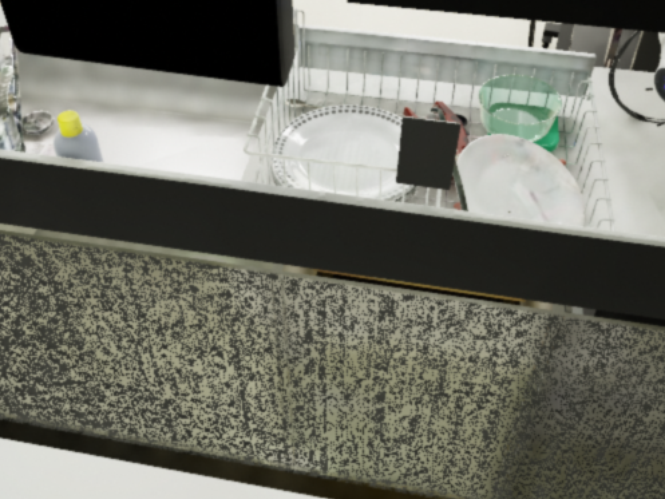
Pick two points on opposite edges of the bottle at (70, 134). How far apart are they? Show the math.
Physical span ≈ 6.2 cm
Edges: (56, 133), (97, 138)
Apparent span = √((97 - 56)² + (138 - 133)²) = 41 px
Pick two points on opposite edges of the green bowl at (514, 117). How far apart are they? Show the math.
Physical span ≈ 14.4 cm
Edges: (479, 99), (558, 113)
Apparent span = √((558 - 479)² + (113 - 99)²) = 80 px
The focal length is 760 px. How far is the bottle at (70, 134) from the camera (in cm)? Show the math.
Distance from the camera = focal length × physical span / apparent span = 760 × 6.2 / 41 = 114.9 cm
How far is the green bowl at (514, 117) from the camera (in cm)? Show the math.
Distance from the camera = focal length × physical span / apparent span = 760 × 14.4 / 80 = 136.8 cm
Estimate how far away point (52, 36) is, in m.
0.980
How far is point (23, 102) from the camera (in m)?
1.745
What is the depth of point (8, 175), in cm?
119.2
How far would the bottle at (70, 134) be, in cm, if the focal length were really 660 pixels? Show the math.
Distance from the camera = focal length × physical span / apparent span = 660 × 6.2 / 41 = 99.8 cm
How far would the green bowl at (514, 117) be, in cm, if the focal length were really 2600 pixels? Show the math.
Distance from the camera = focal length × physical span / apparent span = 2600 × 14.4 / 80 = 468.0 cm
